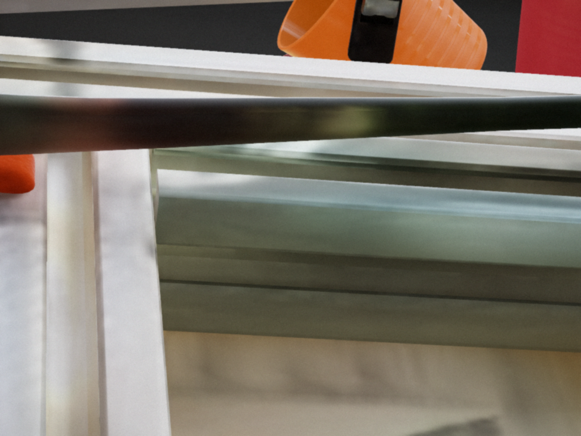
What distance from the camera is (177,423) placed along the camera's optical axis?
439 millimetres

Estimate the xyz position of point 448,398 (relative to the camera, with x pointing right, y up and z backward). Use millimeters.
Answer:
(35, -40, -461)

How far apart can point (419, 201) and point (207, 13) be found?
812 millimetres

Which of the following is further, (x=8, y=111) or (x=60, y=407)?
(x=8, y=111)

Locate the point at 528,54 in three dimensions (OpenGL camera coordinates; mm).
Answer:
(138, 95, -1199)

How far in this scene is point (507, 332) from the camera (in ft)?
1.56

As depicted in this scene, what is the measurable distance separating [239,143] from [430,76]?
8.7 centimetres

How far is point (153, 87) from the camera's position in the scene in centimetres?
50.7

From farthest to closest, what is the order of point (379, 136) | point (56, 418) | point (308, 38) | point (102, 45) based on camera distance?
point (308, 38) → point (102, 45) → point (379, 136) → point (56, 418)

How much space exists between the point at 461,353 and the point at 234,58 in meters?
0.09

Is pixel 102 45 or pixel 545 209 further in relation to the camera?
pixel 102 45

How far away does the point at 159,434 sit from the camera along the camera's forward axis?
0.37 m

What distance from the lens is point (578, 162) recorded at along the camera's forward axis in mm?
489

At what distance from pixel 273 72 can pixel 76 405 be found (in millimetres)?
137

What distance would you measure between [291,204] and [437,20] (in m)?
0.56

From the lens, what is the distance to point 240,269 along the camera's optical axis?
0.47 metres

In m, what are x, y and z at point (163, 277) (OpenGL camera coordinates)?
(-0.029, -0.013, -0.468)

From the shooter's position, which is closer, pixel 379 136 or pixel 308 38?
pixel 379 136

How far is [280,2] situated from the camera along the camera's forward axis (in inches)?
50.89

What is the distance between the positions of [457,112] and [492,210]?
0.077 feet

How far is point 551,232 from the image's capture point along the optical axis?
0.46 metres

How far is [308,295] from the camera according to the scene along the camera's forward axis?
46.6 centimetres

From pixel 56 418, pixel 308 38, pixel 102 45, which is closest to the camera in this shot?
pixel 56 418
